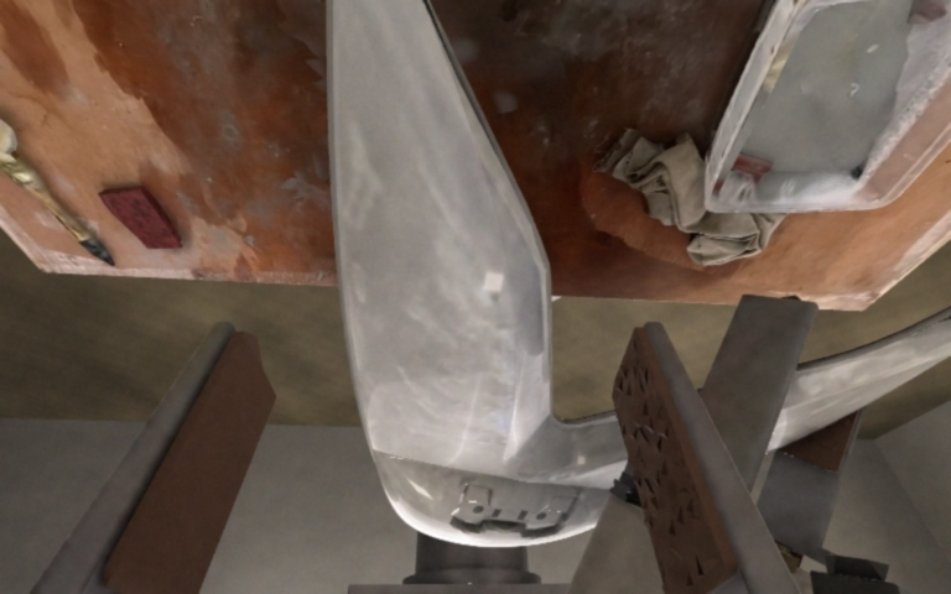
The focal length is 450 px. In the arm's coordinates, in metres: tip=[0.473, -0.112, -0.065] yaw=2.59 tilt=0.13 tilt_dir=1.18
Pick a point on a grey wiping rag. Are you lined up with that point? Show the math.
Grey wiping rag: pixel (673, 167)
Going straight down, the gripper lands at: (444, 275)
Offset right in the picture ~ 0.193 m
Offset up in the picture ~ -0.140 m, after correcting for the viewing angle (in raw pixels, the point is above the landing spot)
Picture right, in the arm's axes = (cos(yaw), sin(yaw)) = (cos(2.59), sin(2.59)) = (-0.852, 0.524)
Picture up, in the arm's axes = (-sin(yaw), cos(yaw)) = (-0.524, -0.852)
Move = offset right * picture right + offset up * picture up = 0.193 * (-0.852, 0.524) + (-0.140) * (-0.524, -0.852) = (-0.091, 0.220) m
New position = tip + move = (0.473, -0.112) + (-0.091, 0.220) = (0.382, 0.108) m
Distance to move = sqrt((-0.091)**2 + 0.220**2) = 0.238 m
Lined up (within 0.02 m)? 0.238 >= 0.02, so no
